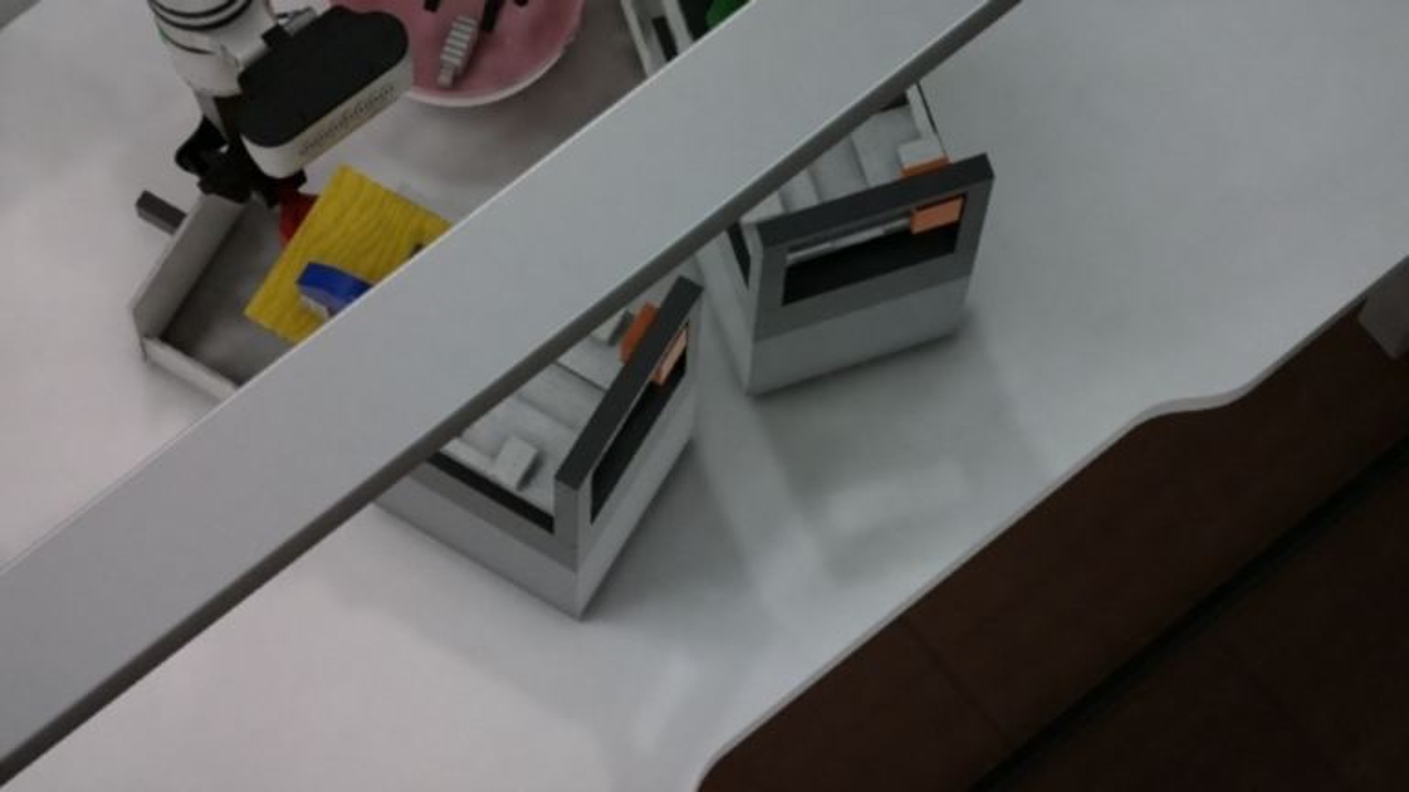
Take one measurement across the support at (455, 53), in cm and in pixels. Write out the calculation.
Physical size ≈ 4.1 cm
Endpoints: (443, 85), (469, 18)
Apparent size = sqrt((469 - 443)^2 + (85 - 18)^2) = 72 px
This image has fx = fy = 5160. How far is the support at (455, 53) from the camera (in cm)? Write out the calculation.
Depth = focal length * physical size / apparent size = 5160 * 4.1 / 72 = 293.8 cm
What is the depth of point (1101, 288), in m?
2.866
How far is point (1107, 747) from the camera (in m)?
3.549
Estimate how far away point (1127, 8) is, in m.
2.916
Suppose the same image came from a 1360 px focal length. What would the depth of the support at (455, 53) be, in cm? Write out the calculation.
Depth = focal length * physical size / apparent size = 1360 * 4.1 / 72 = 77.4 cm
